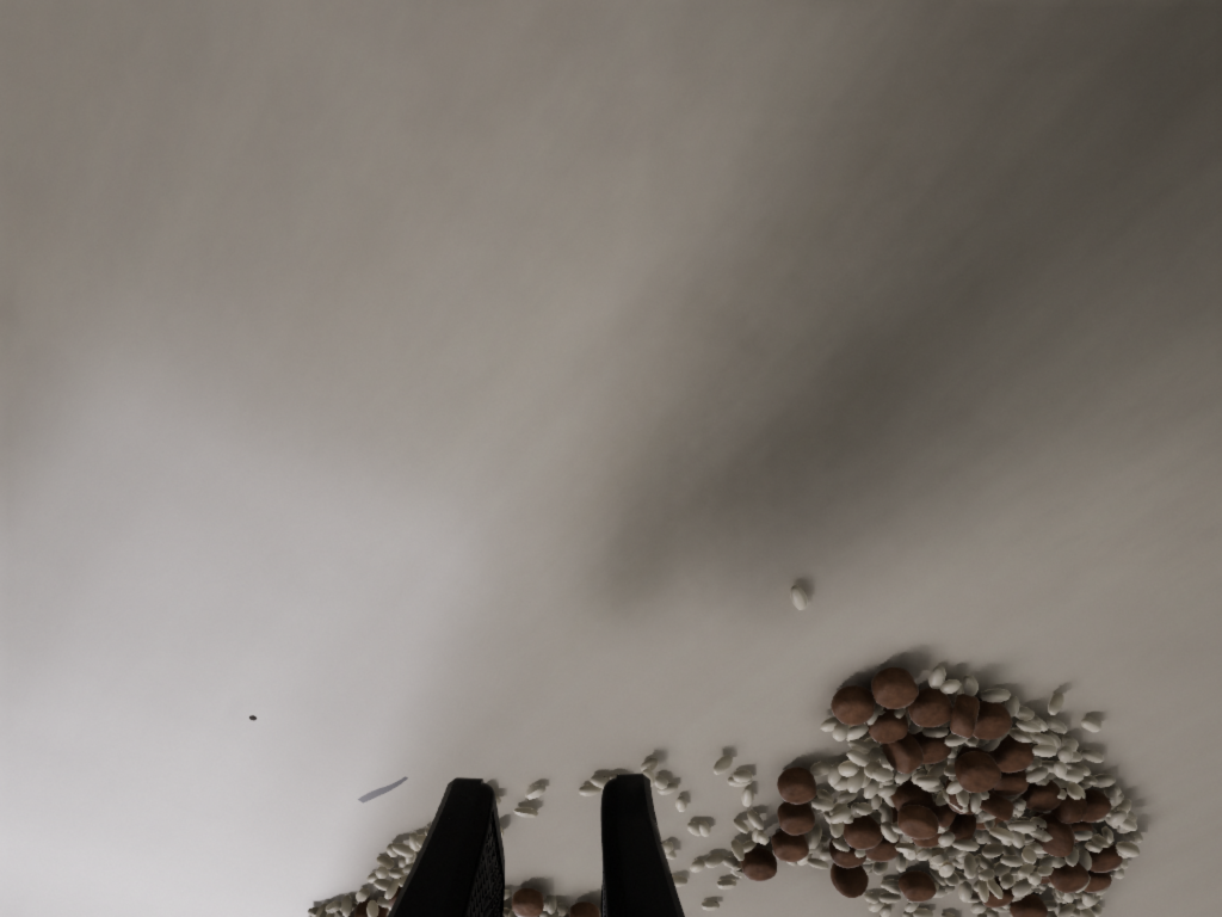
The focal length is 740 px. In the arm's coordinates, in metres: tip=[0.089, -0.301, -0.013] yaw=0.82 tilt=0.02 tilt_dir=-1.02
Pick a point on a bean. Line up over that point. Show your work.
Bean: pixel (855, 708)
Going straight down, the gripper lands at: (562, 683)
Gap right in the image: about 0.052 m
Gap up in the image: about 0.000 m
Image right, in the arm's axes = (cos(yaw), sin(yaw)) = (cos(0.82), sin(0.82)) = (0.682, 0.731)
Image up, in the arm's axes = (-sin(yaw), cos(yaw)) = (-0.731, 0.682)
Move = gap right * image right + gap up * image up = 0.052 * (0.682, 0.731) + 0.000 * (-0.731, 0.682) = (0.035, 0.038) m
New position = tip + move = (0.089, -0.301) + (0.035, 0.038) = (0.124, -0.263) m
Distance to move = sqrt(0.035^2 + 0.038^2) = 0.052 m
Lined up to begin with (within 0.02 m)? 0.052 >= 0.02, so no
